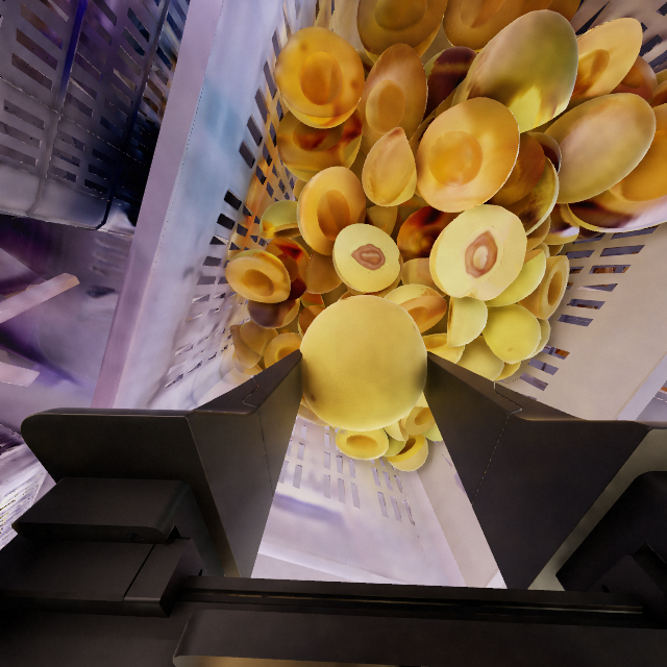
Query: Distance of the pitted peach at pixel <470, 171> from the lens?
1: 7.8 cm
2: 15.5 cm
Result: 2
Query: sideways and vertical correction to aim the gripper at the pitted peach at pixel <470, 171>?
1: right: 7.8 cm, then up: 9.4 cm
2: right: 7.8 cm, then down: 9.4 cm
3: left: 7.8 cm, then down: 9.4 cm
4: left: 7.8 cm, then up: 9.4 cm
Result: 1
